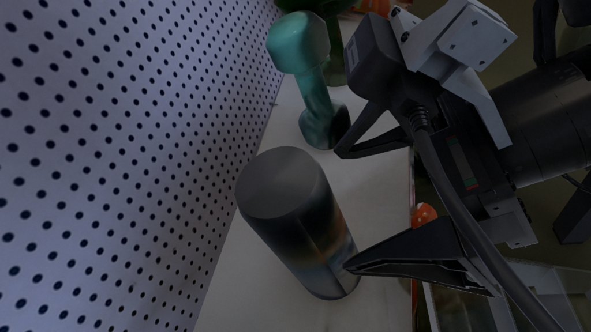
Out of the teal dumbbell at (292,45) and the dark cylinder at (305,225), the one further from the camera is the teal dumbbell.
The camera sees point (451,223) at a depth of 136 millimeters.
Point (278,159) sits 218 millimeters from the camera.
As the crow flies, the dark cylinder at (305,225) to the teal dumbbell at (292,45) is 212 millimeters.
